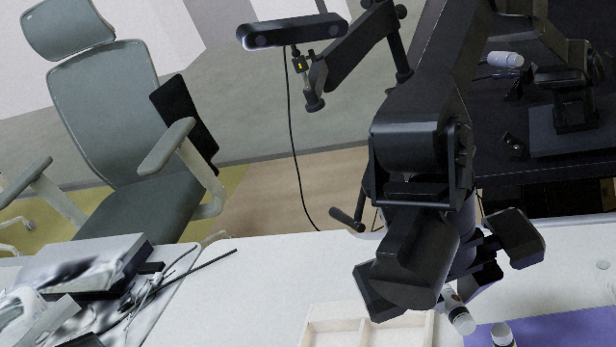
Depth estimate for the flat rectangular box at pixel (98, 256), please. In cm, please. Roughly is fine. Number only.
112
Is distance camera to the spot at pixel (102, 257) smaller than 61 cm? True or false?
False.
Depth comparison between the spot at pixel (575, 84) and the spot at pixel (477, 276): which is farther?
spot at pixel (575, 84)
